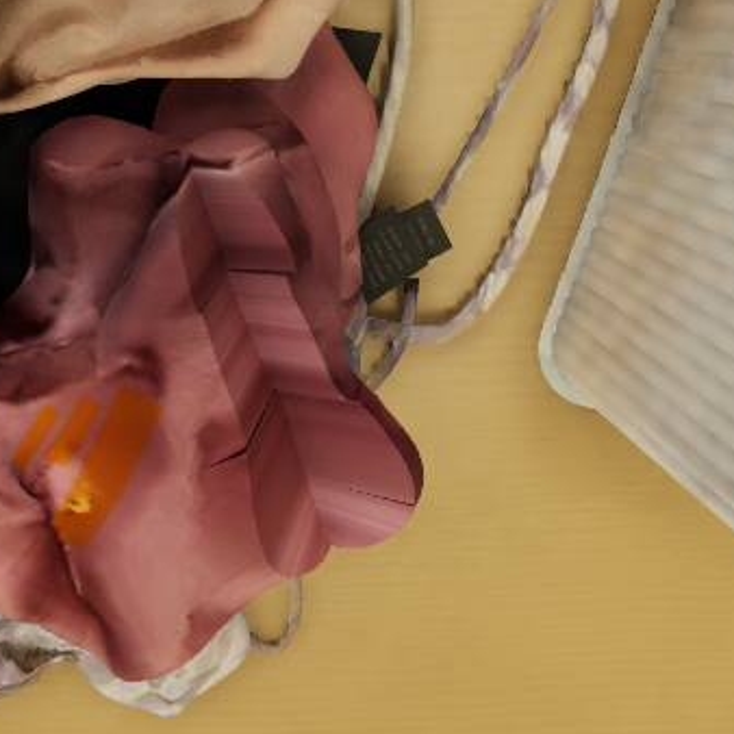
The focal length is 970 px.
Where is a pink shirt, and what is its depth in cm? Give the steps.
Pixel: (66, 489)
Edges: (30, 161), (289, 579)
Apparent size = √((289 - 30)² + (579 - 161)²) = 492 px
Actual size ≈ 13.3 cm
Depth = focal length · actual size / apparent size = 970 · 13.3 / 492 = 26.2 cm
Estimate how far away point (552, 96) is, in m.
0.322
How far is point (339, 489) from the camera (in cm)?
28.6
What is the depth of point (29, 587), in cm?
26.7
